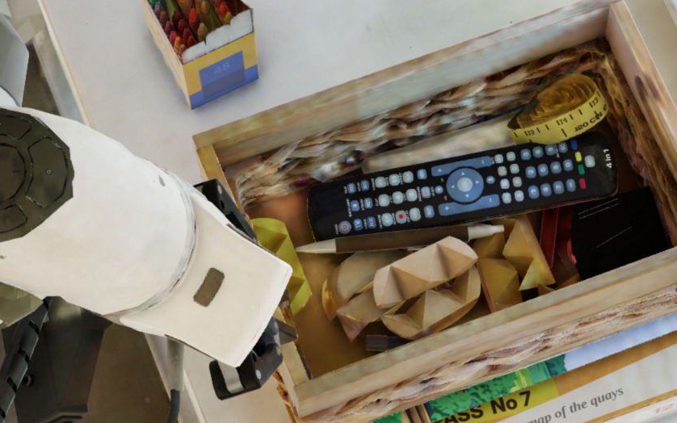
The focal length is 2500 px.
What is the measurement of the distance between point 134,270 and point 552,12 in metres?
0.460

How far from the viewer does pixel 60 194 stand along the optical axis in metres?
1.229

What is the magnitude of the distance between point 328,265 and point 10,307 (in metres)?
0.447

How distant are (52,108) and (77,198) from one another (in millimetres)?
1800

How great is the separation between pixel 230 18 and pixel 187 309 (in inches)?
17.28

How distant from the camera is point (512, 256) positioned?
169.1 centimetres

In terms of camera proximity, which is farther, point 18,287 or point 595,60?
point 595,60

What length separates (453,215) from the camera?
1.697 metres

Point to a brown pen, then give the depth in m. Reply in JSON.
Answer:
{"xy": [408, 242], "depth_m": 1.686}

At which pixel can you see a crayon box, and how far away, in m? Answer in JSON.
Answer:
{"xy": [202, 27], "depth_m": 1.737}

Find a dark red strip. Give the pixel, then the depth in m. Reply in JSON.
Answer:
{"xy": [545, 244], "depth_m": 1.704}

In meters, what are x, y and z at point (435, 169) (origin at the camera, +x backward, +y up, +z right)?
(-1.709, 0.028, 0.066)

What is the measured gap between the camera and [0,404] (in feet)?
4.480

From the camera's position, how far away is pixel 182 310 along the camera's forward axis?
1339mm

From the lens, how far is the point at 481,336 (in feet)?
5.205

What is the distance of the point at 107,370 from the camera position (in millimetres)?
2898

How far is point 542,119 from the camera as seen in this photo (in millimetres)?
1703

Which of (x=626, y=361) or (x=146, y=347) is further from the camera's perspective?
(x=146, y=347)

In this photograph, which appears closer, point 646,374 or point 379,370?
point 379,370

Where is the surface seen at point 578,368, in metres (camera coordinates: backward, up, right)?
(-1.702, -0.107, 0.164)
